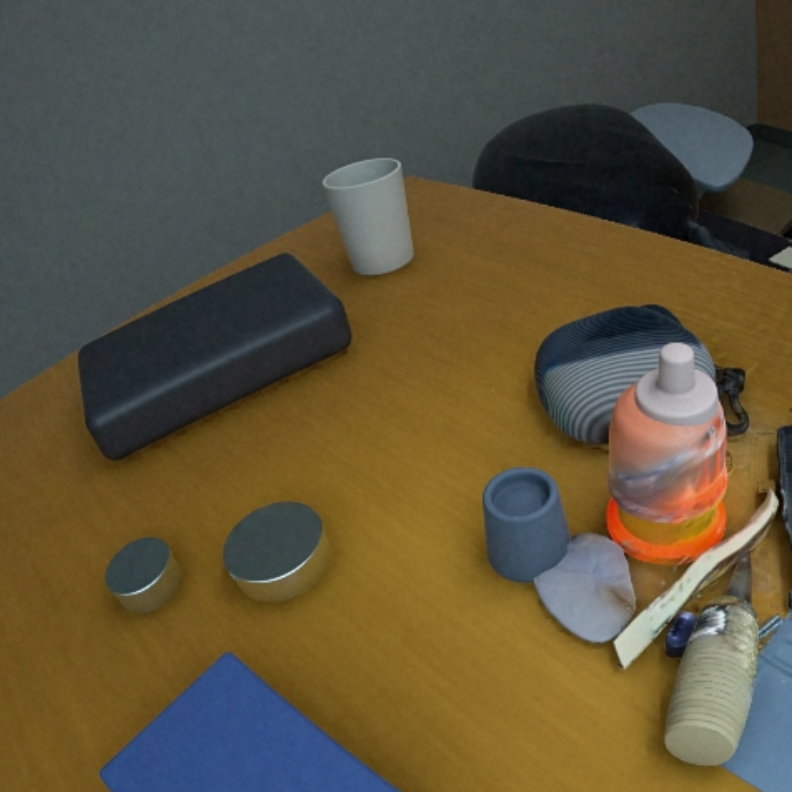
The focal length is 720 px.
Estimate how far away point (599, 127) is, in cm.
104.3
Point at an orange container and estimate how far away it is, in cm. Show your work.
Position in the image: (651, 455)
Opposite edges: (609, 454), (725, 454)
Size in the image = 725 - 609 = 116 px
True size ≈ 5.1 cm
Depth = focal length · true size / size in the image = 720 · 5.1 / 116 = 31.7 cm
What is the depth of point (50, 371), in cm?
58.5
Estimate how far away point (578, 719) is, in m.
0.28
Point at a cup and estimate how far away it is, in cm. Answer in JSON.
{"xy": [363, 195], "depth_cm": 54.7}
